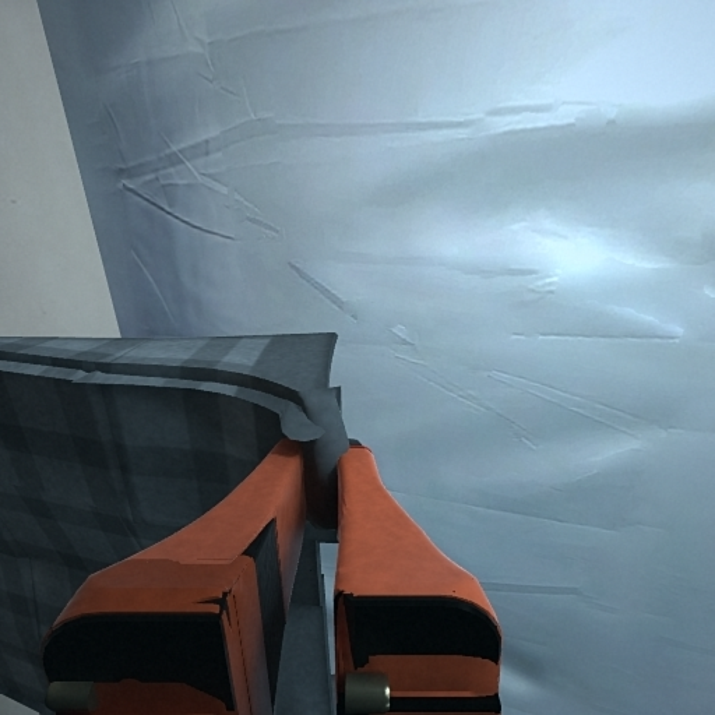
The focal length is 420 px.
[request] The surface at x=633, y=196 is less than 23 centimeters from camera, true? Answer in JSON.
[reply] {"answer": false}
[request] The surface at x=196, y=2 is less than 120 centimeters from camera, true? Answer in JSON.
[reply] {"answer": true}
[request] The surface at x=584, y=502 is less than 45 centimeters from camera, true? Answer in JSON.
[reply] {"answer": false}
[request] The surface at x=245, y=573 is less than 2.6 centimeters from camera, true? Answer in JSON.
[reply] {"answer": false}
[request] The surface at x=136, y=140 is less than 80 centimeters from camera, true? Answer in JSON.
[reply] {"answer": true}
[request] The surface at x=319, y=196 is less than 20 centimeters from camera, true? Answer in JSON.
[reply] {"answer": false}
